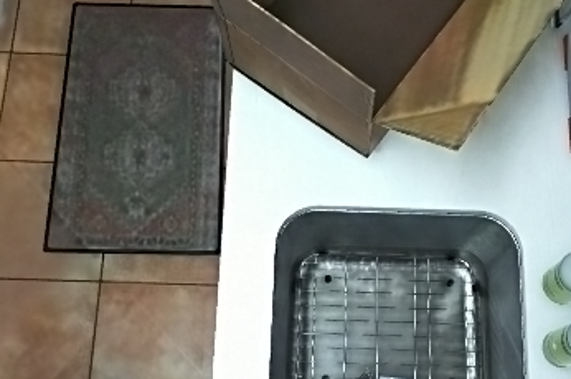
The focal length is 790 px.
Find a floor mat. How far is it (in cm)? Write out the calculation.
Position in the image: (111, 147)
Opposite edges: (58, 127), (224, 131)
Size in the image = √((224 - 58)² + (131 - 127)²) = 166 px
Actual size ≈ 48.4 cm
Distance = focal length × actual size / size in the image = 790 × 48.4 / 166 = 230.3 cm
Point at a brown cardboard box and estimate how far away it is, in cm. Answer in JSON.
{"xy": [335, 20], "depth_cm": 144.5}
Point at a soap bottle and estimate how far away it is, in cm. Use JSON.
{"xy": [558, 284], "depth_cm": 124.1}
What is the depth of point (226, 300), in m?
1.293
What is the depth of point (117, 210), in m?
2.258
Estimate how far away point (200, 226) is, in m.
2.254
